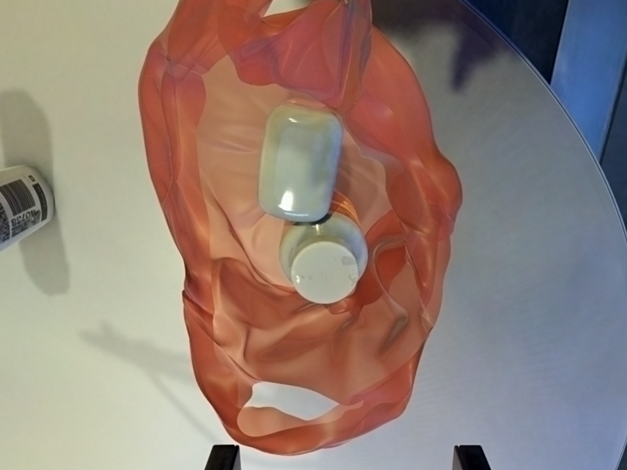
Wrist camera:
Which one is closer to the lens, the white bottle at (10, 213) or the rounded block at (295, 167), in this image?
The rounded block
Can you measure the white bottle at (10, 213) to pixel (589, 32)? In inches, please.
60.2 inches
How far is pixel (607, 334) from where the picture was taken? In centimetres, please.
39.3 centimetres
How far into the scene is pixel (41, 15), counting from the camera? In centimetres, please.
30.7 centimetres
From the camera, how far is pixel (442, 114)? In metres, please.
0.329 metres
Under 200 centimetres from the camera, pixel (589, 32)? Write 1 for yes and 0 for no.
1
